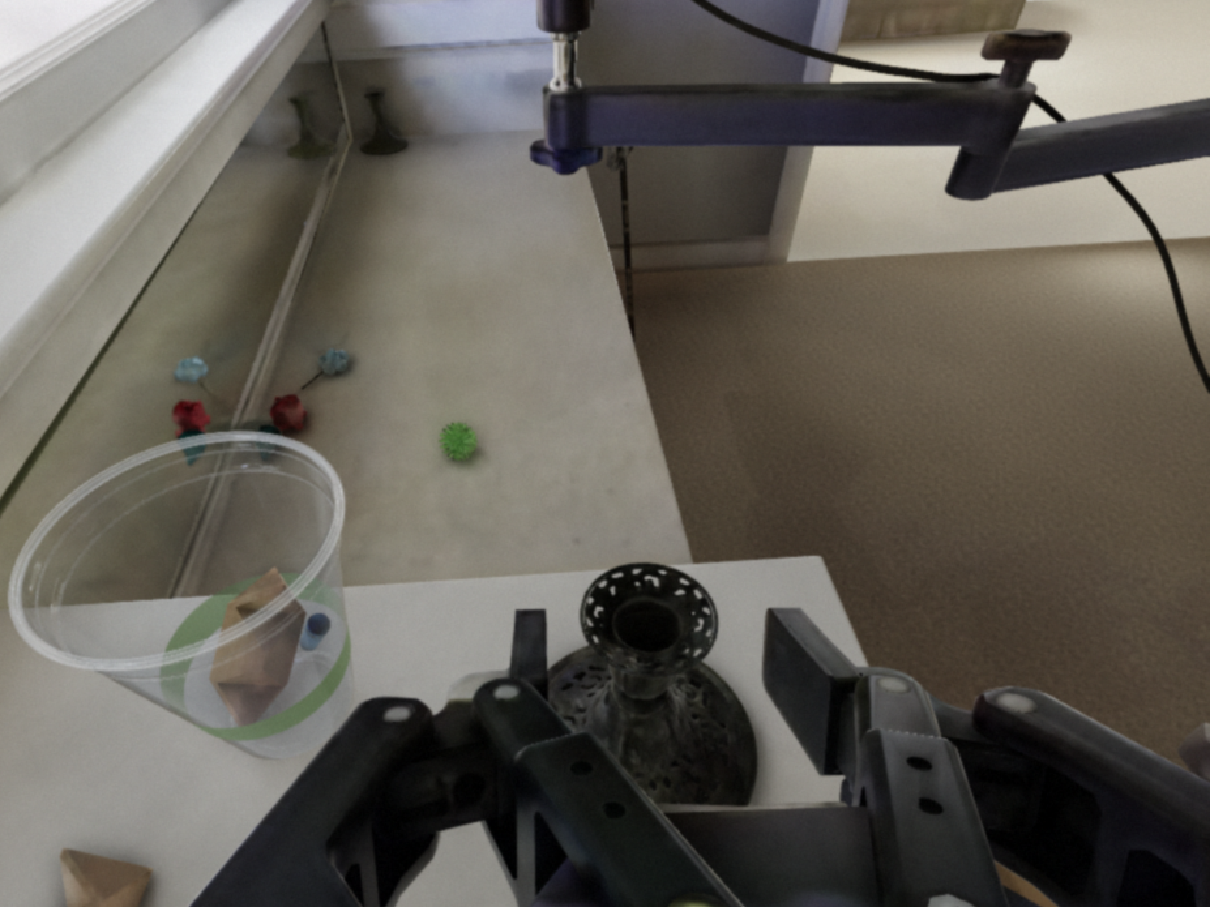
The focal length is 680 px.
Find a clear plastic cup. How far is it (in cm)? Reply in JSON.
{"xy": [153, 555], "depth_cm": 24.8}
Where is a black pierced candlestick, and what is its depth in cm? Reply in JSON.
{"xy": [658, 719], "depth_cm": 23.9}
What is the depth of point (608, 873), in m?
0.075
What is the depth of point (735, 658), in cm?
30.0
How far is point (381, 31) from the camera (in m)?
1.224
